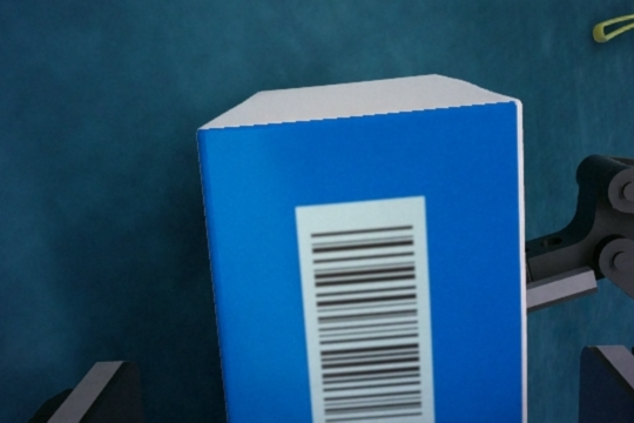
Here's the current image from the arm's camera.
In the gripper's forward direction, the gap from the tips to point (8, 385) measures 1.7 cm.
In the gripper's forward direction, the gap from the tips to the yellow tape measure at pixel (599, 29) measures 23.7 cm.
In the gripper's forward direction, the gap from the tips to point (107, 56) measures 4.1 cm.
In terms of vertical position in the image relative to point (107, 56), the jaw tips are further down.
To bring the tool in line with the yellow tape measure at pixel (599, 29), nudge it right.
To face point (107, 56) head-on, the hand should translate 5.9 cm to the left and 6.5 cm up.
